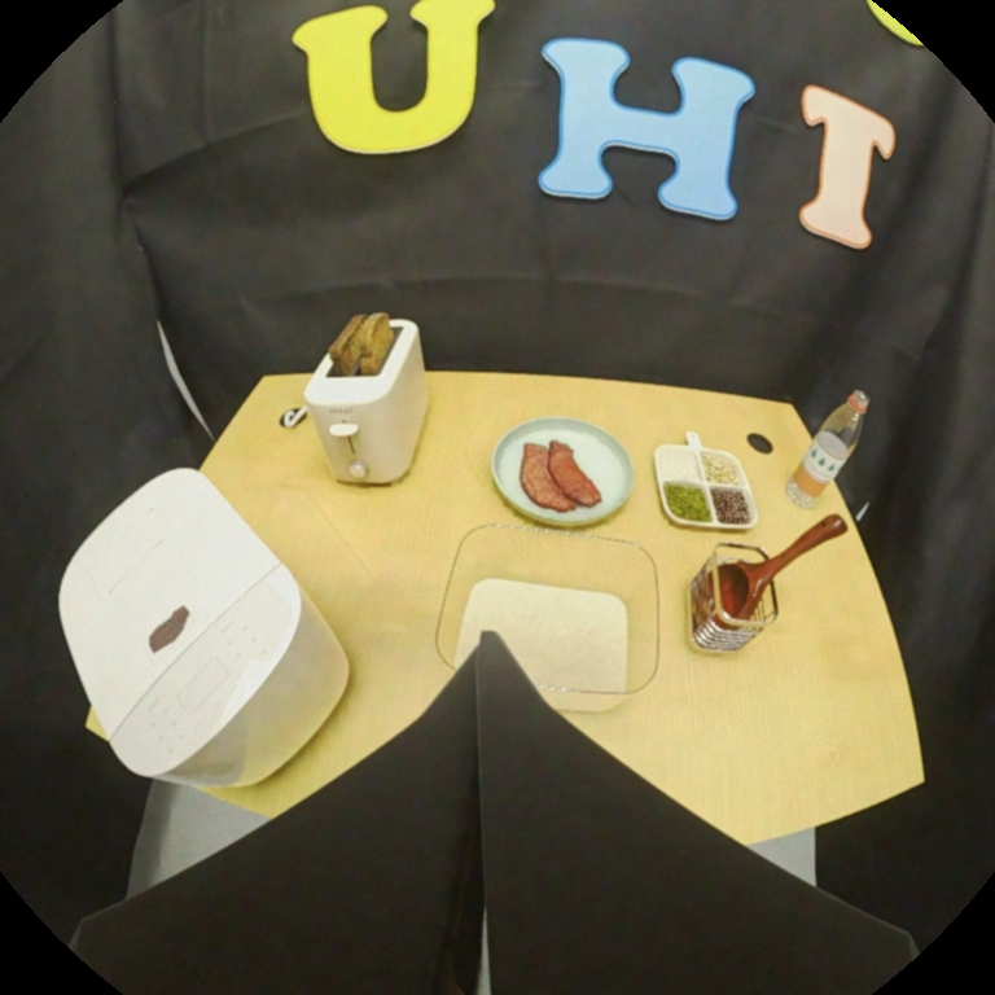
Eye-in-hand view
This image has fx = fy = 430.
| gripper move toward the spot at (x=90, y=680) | 36.1 cm to the left, 17.3 cm down, 10.7 cm forward |
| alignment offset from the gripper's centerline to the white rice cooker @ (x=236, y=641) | 19.7 cm to the left, 13.4 cm down |
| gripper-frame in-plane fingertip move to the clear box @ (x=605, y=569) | 12.2 cm to the right, 16.4 cm down |
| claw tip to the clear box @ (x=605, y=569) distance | 40.7 cm |
